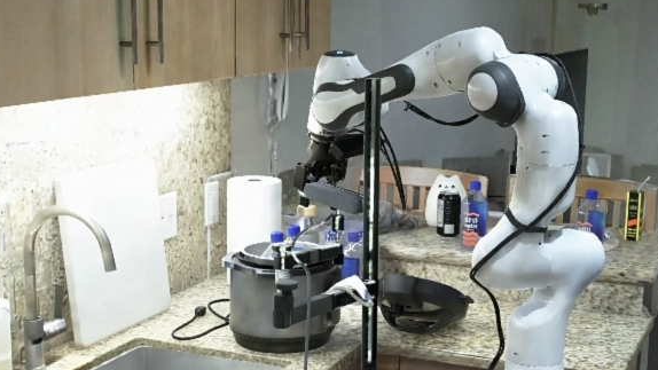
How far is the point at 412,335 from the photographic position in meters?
2.655

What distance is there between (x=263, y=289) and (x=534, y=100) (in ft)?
2.454

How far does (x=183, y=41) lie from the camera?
2365 mm

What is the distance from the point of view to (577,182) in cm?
363.5

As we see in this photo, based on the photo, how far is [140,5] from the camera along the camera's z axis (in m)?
2.207

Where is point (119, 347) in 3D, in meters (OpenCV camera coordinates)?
(-0.465, 0.362, 2.552)

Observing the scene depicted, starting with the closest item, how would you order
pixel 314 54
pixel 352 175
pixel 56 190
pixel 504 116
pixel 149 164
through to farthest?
pixel 504 116 < pixel 56 190 < pixel 149 164 < pixel 314 54 < pixel 352 175

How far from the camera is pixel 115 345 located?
8.361ft

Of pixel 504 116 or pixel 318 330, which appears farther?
pixel 318 330

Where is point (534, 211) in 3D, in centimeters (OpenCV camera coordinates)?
(37.2, 4.8, 207.8)

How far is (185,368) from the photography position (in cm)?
257.2

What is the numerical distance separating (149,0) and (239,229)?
93.3cm

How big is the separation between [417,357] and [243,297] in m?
0.415

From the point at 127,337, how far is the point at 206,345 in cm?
19.3

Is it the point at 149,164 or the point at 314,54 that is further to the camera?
the point at 314,54

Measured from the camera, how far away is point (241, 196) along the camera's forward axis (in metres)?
3.014

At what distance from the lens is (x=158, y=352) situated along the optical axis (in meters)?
2.594
